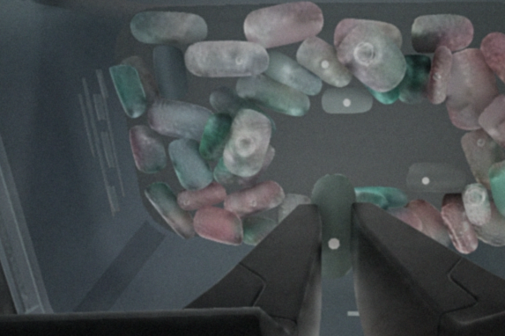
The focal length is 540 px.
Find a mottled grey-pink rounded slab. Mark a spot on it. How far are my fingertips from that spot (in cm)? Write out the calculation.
Where the fingertips would meet: at (331, 227), depth ≈ 11.3 cm
Mottled grey-pink rounded slab: at (428, 27), depth ≈ 15.7 cm
Forward = object depth - fingertip depth = 15.7 - 11.3 = 4.4 cm
Right of the fingertips ≈ 2.9 cm
Down from the fingertips ≈ -5.7 cm
Total distance = √(forward² + right² + down²) = √(4.4² + 2.9² + (-5.7)²) = 7.8 cm
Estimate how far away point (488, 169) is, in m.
0.172
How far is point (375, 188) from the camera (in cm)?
18.2
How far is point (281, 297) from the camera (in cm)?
6.6
